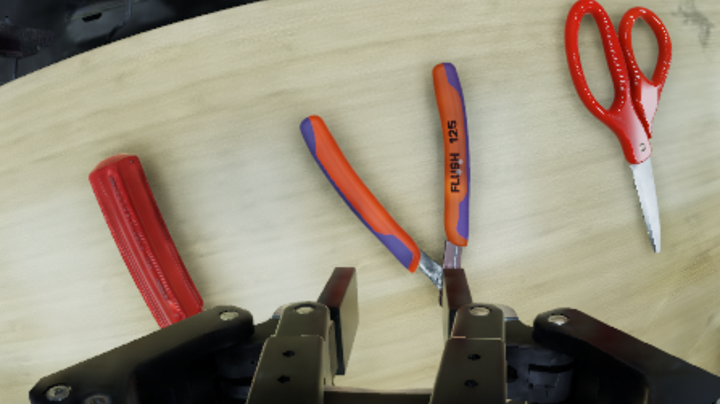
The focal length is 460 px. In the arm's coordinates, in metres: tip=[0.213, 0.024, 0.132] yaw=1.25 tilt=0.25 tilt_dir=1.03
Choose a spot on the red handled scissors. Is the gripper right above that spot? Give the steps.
Red handled scissors: pixel (627, 95)
Going straight down, the gripper lands at: (372, 232)
Offset right in the image ≈ 0.138 m
Offset up in the image ≈ 0.069 m
Image right, in the arm's axes = (cos(yaw), sin(yaw)) = (cos(1.25), sin(1.25)) = (0.315, 0.949)
Image up, in the arm's axes = (-sin(yaw), cos(yaw)) = (-0.949, 0.315)
Move = offset right × image right + offset up × image up = 0.138 × (0.315, 0.949) + 0.069 × (-0.949, 0.315) = (-0.022, 0.153) m
Goal = tip + move = (0.213, 0.024) + (-0.022, 0.153) = (0.191, 0.177) m
Distance to move = √((-0.022)² + 0.153²) = 0.155 m
Lined up (within 0.02 m)? 0.155 ≥ 0.02, so no
